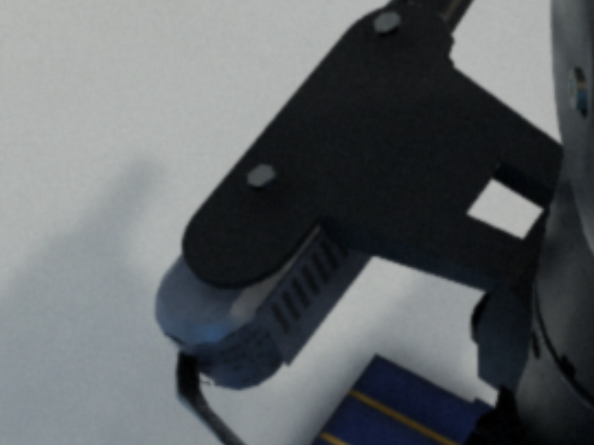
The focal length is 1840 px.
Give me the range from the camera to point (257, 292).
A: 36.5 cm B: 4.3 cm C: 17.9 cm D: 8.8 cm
A
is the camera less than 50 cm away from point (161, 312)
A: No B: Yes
B
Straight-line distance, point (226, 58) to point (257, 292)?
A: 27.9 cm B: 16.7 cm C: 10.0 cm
A
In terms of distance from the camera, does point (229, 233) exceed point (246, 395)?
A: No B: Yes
A
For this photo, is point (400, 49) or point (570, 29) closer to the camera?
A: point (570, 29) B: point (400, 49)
A
